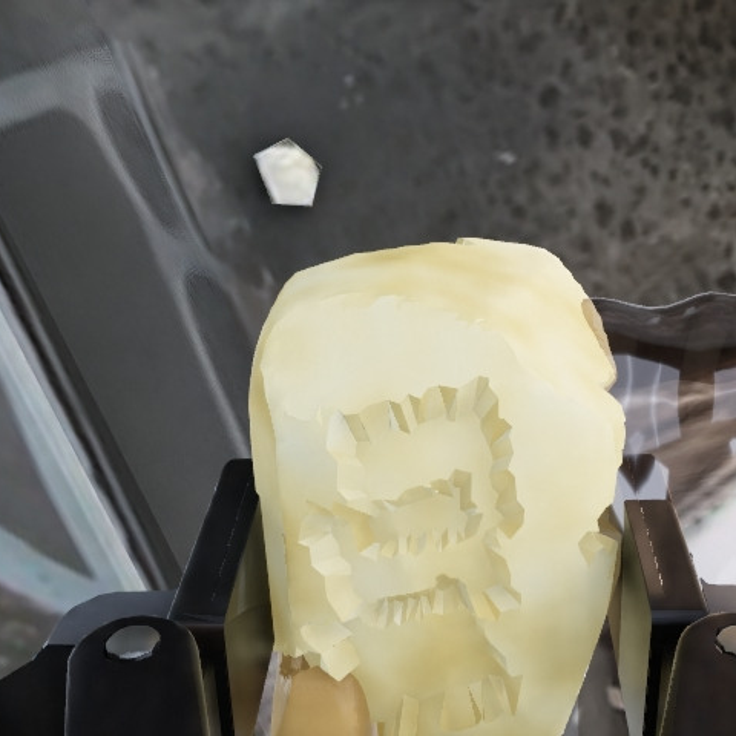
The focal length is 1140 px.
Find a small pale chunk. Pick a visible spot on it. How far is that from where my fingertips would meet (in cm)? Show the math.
Where the fingertips would meet: at (443, 511), depth ≈ 15.3 cm
Small pale chunk: at (282, 161), depth ≈ 38.2 cm
Ahead = object depth - fingertip depth = 38.2 - 15.3 = 22.9 cm
Right of the fingertips ≈ -5.6 cm
Down from the fingertips ≈ -8.9 cm
Straight-line distance = √(ahead² + right² + down²) = √(22.9² + (-5.6)² + (-8.9)²) = 25.2 cm
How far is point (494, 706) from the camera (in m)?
0.14
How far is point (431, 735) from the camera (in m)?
0.14
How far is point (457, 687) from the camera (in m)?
0.14
